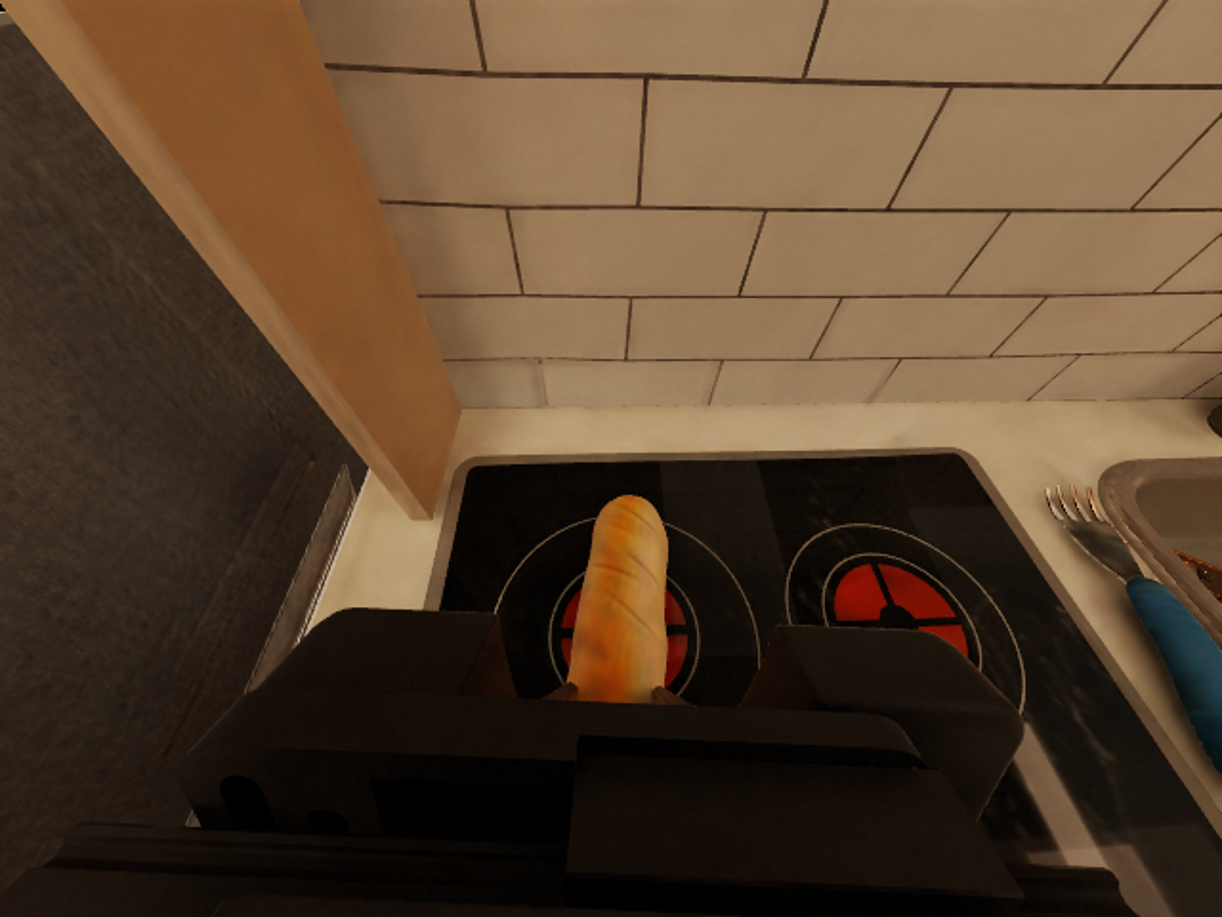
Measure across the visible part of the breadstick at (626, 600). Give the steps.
Actual size ≈ 3.0 cm
Opposite edges: (580, 595), (664, 605)
Size in the image = √((664 − 580)² + (605 − 595)²) = 85 px
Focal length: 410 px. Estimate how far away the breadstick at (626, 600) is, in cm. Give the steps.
Depth = focal length × actual size ÷ size in the image = 410 × 3.0 ÷ 85 = 14.5 cm
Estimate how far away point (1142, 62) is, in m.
0.130
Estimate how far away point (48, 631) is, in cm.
20.3
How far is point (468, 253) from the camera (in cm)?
17.1
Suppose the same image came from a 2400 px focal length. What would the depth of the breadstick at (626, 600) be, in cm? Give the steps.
Depth = focal length × actual size ÷ size in the image = 2400 × 3.0 ÷ 85 = 84.7 cm
